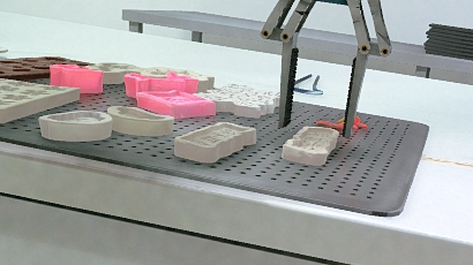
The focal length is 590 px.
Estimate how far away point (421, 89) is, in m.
1.17
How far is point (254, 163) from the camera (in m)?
0.50
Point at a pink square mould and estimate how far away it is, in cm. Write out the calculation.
Location: (188, 108)
Edge pixels: (137, 104), (215, 104)
Size in pixels = 215 - 137 = 78 px
Real size ≈ 8.5 cm
Distance from the camera = focal length · real size / size in pixels = 590 · 8.5 / 78 = 64.3 cm
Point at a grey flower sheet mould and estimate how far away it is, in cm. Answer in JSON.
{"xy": [14, 104], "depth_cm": 52.4}
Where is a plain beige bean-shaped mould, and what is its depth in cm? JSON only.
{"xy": [120, 116], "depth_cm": 52.9}
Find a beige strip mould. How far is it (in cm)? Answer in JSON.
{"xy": [321, 142], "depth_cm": 56.6}
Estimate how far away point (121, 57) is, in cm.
103.3
